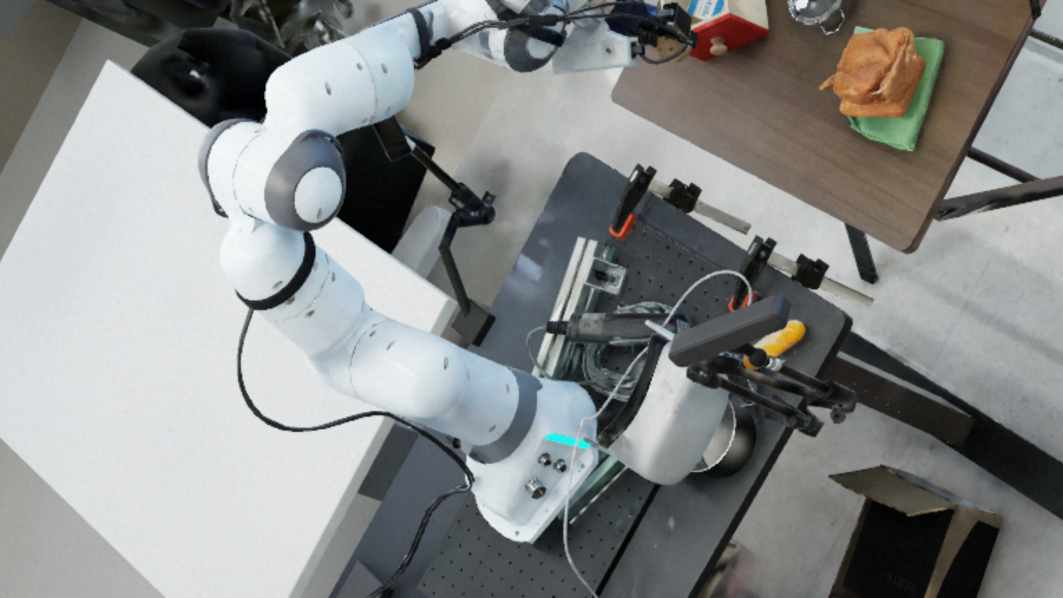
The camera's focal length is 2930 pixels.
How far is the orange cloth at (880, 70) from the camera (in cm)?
382.3
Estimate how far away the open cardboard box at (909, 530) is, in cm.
432.4
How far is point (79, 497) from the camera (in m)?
4.707
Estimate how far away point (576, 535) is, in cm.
391.7
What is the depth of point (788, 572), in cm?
459.8
